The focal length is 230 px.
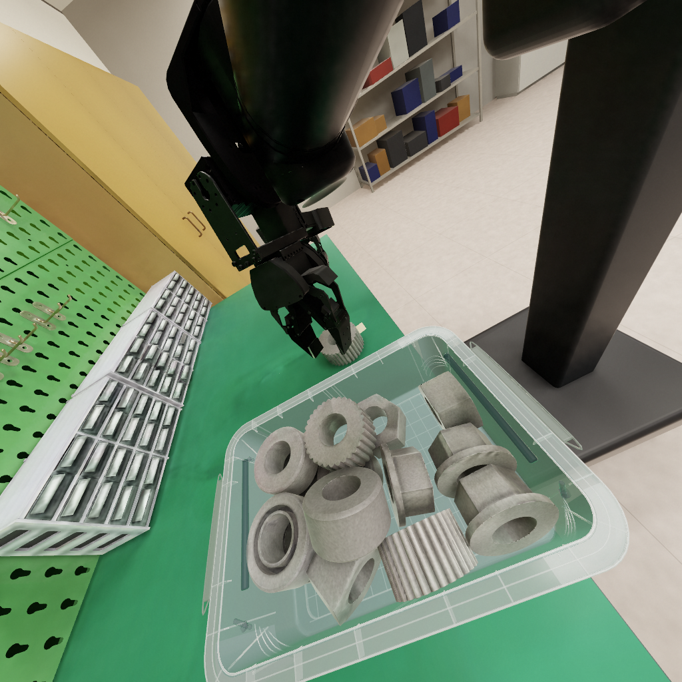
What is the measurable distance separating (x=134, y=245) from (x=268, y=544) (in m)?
1.403

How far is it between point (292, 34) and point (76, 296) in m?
1.151

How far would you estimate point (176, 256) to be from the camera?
1.204 metres

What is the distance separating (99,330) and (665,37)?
1379mm

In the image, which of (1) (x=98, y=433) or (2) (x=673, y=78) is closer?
(2) (x=673, y=78)

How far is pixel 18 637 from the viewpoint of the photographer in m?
0.413

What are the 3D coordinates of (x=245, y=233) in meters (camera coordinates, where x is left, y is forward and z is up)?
(0.093, 0.228, 0.105)

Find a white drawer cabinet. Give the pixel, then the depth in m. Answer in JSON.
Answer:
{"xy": [88, 495], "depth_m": 0.472}

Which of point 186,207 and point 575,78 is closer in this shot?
point 575,78

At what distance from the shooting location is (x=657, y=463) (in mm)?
807

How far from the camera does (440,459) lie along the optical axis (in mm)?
308

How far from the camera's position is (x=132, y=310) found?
98.3 centimetres

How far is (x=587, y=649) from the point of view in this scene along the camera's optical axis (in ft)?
0.731

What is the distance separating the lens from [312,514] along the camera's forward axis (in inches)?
10.04

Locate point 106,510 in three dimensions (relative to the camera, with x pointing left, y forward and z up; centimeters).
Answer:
(48.5, 48.5, -35.1)

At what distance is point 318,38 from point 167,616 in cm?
72.5

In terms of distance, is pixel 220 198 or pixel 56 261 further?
pixel 56 261

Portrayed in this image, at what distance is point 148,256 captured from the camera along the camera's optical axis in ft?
3.807
